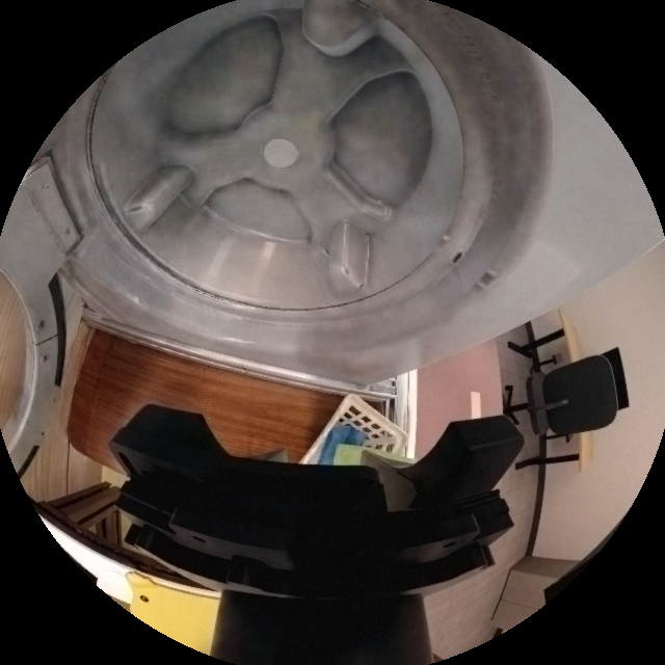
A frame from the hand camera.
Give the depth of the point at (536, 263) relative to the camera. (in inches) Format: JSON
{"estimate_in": 3.0}

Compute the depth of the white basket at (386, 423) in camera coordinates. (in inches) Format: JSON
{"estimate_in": 10.6}

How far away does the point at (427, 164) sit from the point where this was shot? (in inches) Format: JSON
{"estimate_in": 5.5}

